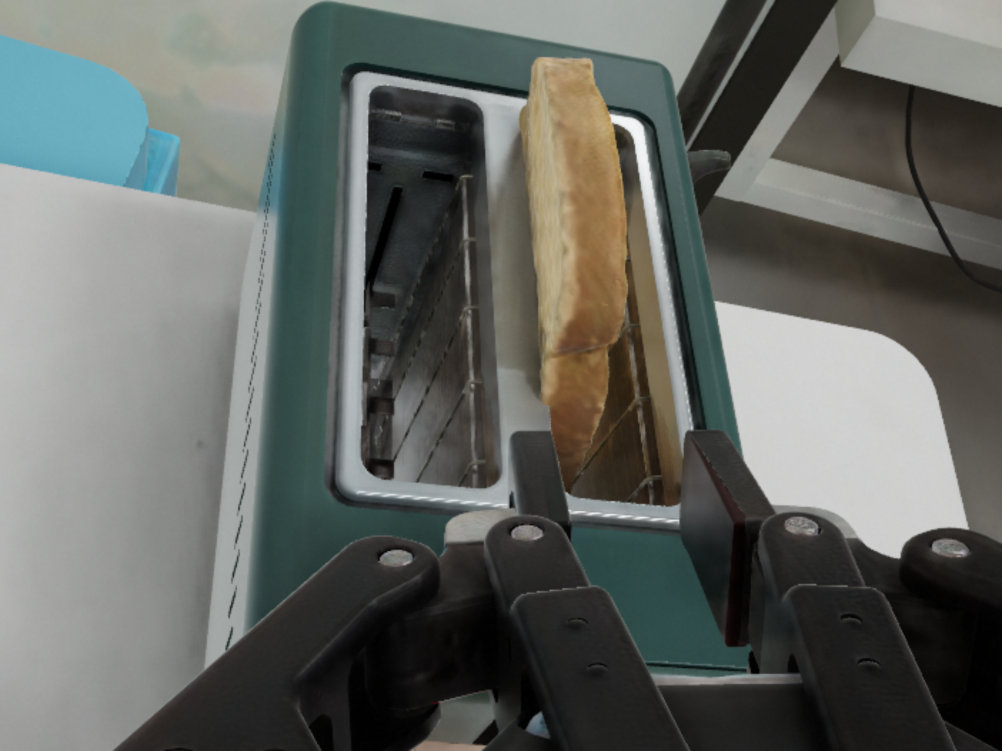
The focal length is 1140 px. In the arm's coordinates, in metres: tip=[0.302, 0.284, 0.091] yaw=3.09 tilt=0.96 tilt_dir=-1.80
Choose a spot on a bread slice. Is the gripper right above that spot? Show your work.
Bread slice: at (575, 129)
Spot straight below the gripper: (522, 609)
Gap right in the image: about 0.006 m
Gap up in the image: about 0.105 m
Image right, in the arm's axes = (cos(yaw), sin(yaw)) = (cos(3.09), sin(3.09)) = (-0.999, 0.052)
Image up, in the arm's axes = (-sin(yaw), cos(yaw)) = (-0.052, -0.999)
Move = gap right * image right + gap up * image up = 0.006 * (-0.999, 0.052) + 0.105 * (-0.052, -0.999) = (-0.011, -0.105) m
New position = tip + move = (0.302, 0.284) + (-0.011, -0.105) = (0.291, 0.179) m
Distance to move = sqrt((-0.011)^2 + (-0.105)^2) = 0.106 m
Lined up (within 0.02 m)? 0.106 >= 0.02, so no
